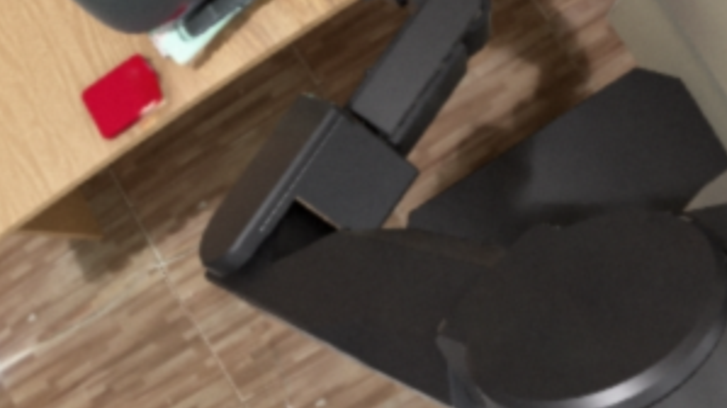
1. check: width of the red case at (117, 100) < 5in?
Yes
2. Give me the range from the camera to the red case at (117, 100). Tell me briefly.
The red case at (117, 100) lies at roughly 32.7in from the camera.
